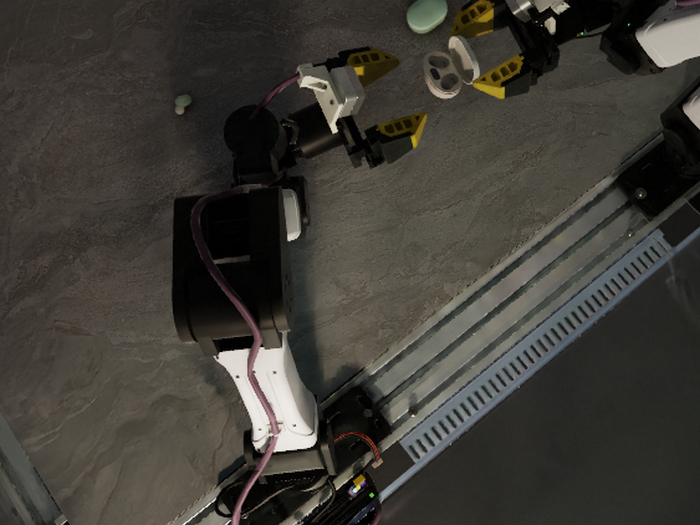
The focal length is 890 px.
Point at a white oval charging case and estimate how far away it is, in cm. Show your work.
Location: (450, 71)
Endpoints: (426, 83), (473, 53)
Span in pixels = sqrt((473 - 426)^2 + (83 - 53)^2) = 56 px
Physical span ≈ 6.5 cm
Distance = focal length * physical span / span in pixels = 890 * 6.5 / 56 = 103.3 cm
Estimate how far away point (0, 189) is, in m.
1.15
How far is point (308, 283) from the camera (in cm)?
111.1
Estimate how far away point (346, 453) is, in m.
1.04
